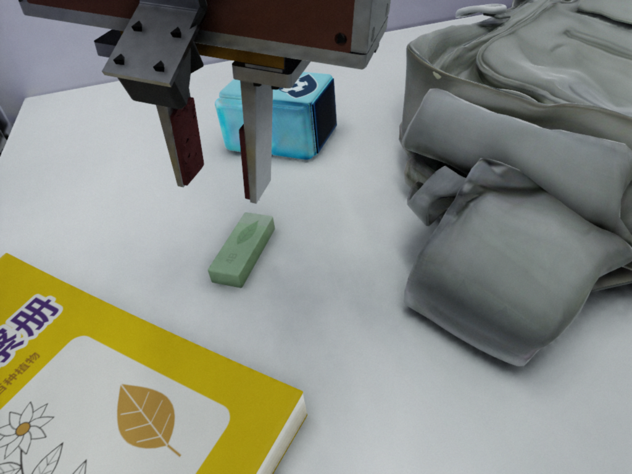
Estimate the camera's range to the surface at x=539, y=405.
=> 0.223 m
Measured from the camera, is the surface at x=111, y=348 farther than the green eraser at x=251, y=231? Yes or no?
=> no
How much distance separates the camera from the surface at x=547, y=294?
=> 0.212 m
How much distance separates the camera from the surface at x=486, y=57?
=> 0.373 m
